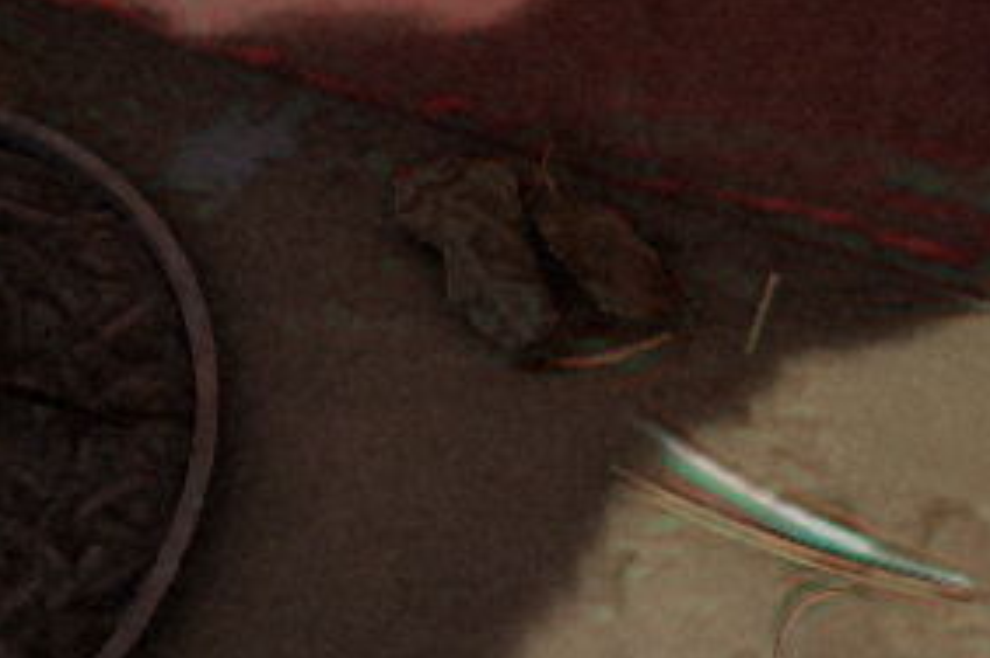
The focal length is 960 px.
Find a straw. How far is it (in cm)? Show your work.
Pixel: (897, 582)
Edge pixels: (605, 478), (966, 605)
Apparent size = √((966 − 605)² + (605 − 478)²) = 383 px
True size ≈ 8.2 cm
Distance = focal length × true size / apparent size = 960 × 8.2 / 383 = 20.6 cm
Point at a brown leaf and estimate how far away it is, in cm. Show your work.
Pixel: (620, 260)
Edge pixels: (573, 275), (622, 226)
Apparent size = √((622 − 573)² + (275 − 226)²) = 69 px
True size ≈ 1.5 cm
Distance = focal length × true size / apparent size = 960 × 1.5 / 69 = 20.9 cm
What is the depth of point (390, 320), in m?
0.22
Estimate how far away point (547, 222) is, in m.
0.22
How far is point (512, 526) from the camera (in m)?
0.20
